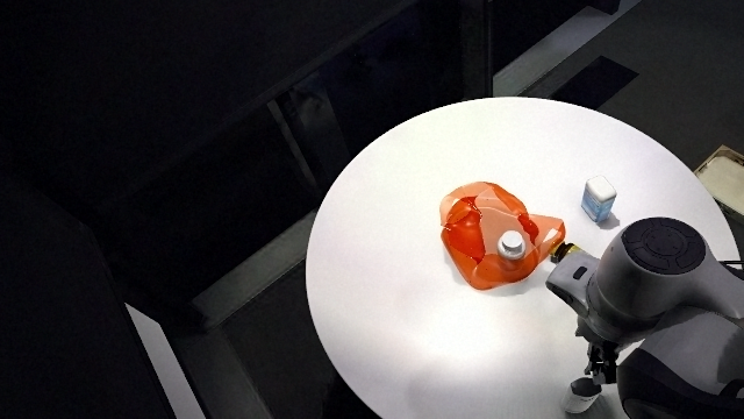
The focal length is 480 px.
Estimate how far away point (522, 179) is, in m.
1.145
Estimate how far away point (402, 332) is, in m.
0.988
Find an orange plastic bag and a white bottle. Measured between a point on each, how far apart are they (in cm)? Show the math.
Orange plastic bag: at (478, 249), depth ≈ 96.9 cm
White bottle: at (517, 256), depth ≈ 95.6 cm
Difference in the image plane ≈ 7.7 cm
Depth difference = 96.9 − 95.6 = 1.3 cm
Straight-line distance = √(difference in the image plane² + depth difference²) = √(7.7² + 1.3²) = 7.8 cm
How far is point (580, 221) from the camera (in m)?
1.054
